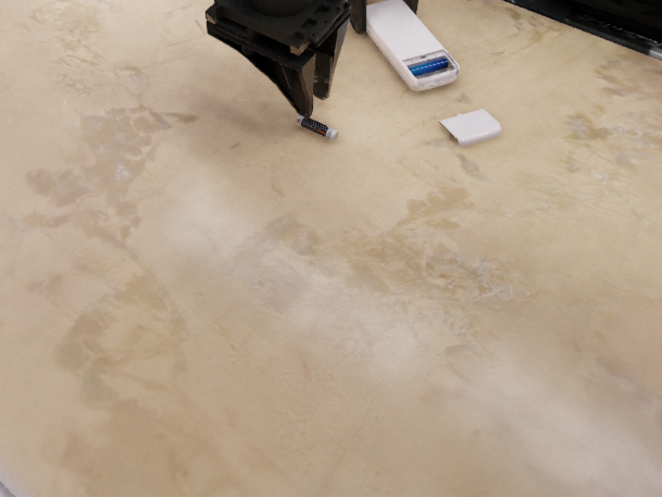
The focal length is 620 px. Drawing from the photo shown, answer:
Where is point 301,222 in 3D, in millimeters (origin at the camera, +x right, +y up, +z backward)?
(-26, 22, -531)

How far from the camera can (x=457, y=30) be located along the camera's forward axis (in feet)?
2.313

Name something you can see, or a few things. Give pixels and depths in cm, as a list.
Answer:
- white remote control [408,35]: 66.5 cm

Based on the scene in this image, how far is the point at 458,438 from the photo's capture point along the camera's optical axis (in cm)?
43.0

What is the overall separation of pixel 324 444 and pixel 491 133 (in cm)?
33.9

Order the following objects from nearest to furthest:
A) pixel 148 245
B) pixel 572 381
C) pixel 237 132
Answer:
1. pixel 572 381
2. pixel 148 245
3. pixel 237 132

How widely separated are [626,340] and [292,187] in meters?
0.288

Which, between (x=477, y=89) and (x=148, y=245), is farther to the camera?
(x=477, y=89)

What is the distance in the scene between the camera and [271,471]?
0.405 m

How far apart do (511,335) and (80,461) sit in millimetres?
323

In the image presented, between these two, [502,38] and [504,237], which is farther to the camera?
[502,38]

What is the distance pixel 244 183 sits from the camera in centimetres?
55.3

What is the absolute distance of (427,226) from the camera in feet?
1.764

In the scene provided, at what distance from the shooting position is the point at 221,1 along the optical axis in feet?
1.654

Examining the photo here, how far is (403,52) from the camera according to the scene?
0.648 metres

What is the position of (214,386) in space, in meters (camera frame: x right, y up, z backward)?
(-0.084, -0.099, -0.436)

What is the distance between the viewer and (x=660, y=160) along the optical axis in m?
0.602

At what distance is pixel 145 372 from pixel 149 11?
45.6 cm
